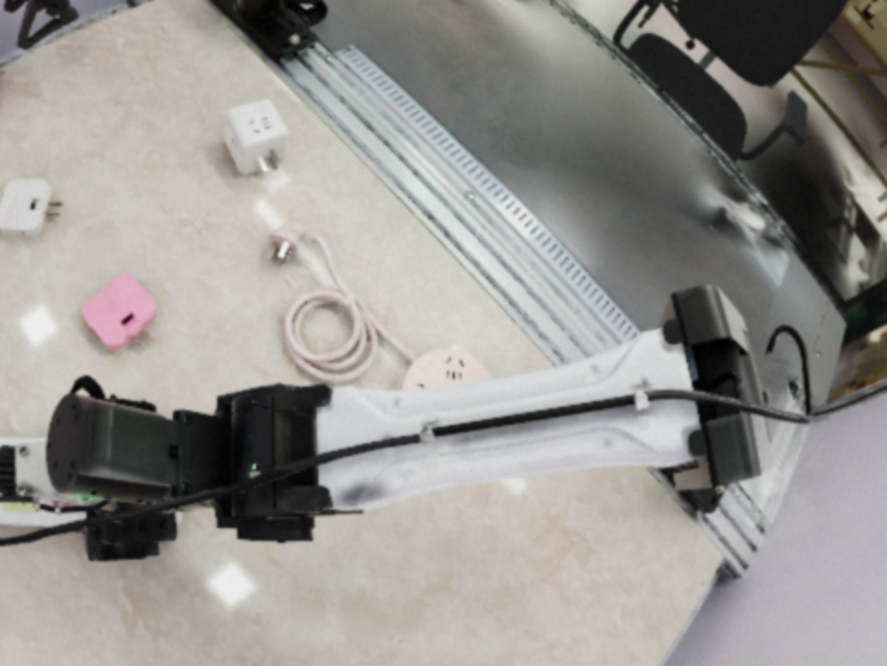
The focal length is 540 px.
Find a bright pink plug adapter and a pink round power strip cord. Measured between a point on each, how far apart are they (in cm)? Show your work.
Bright pink plug adapter: pixel (122, 321), depth ≈ 47.4 cm
Pink round power strip cord: pixel (287, 234), depth ≈ 53.7 cm
Difference in the image plane ≈ 17.4 cm
Depth difference = 53.7 - 47.4 = 6.3 cm
Straight-line distance = √(difference in the image plane² + depth difference²) = √(17.4² + 6.3²) = 18.5 cm
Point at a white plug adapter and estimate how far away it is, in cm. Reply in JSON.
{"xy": [26, 197], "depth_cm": 49.8}
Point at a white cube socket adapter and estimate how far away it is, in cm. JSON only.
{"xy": [262, 144], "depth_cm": 56.4}
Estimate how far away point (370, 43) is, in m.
0.754
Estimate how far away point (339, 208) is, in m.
0.611
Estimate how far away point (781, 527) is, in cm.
52.4
